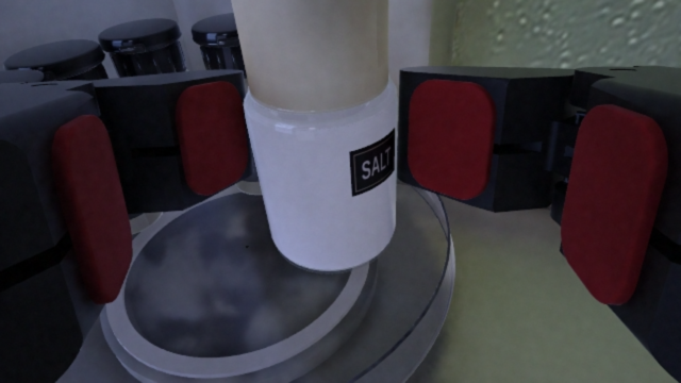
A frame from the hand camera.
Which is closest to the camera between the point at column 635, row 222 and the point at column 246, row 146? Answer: The point at column 635, row 222
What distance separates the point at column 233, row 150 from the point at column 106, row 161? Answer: About 5.8 centimetres
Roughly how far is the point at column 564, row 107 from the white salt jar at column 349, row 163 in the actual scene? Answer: About 6.2 centimetres
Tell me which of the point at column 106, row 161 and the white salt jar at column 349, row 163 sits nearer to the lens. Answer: The point at column 106, row 161
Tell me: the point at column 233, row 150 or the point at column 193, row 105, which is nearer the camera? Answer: The point at column 193, row 105
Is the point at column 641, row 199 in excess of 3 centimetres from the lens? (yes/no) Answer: Yes
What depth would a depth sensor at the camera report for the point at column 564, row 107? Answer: About 11.1 centimetres
